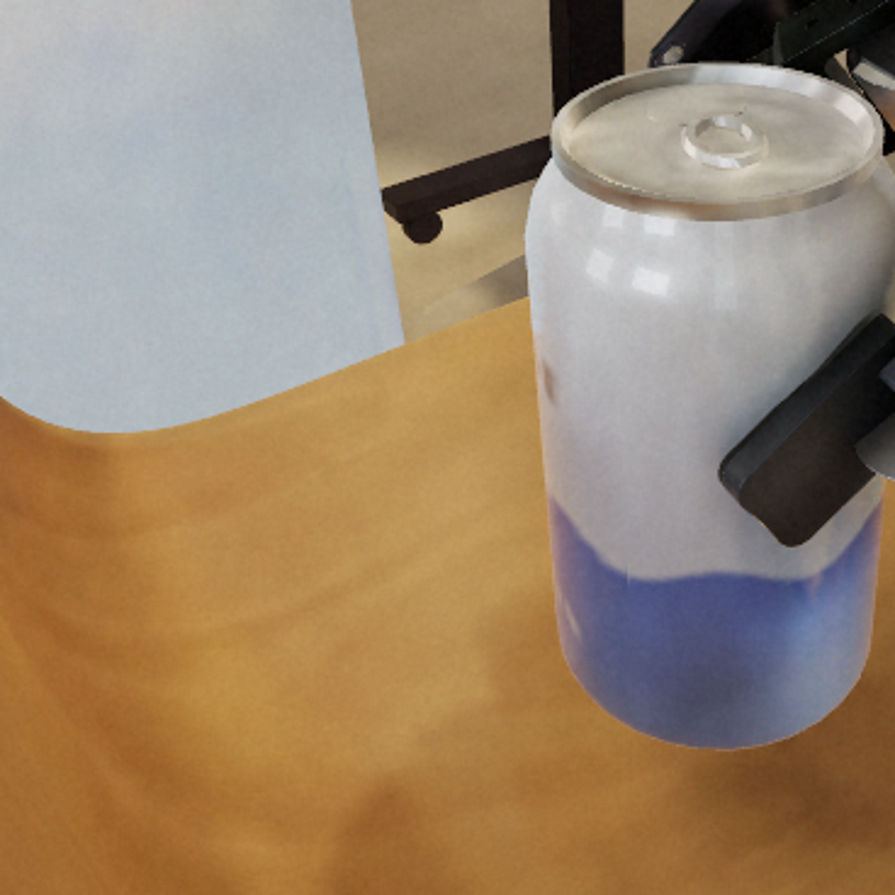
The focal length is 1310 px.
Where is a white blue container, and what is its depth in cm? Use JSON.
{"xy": [701, 329], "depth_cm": 19.9}
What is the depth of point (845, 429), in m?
0.206
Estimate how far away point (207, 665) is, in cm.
31.6
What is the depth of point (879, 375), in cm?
20.4
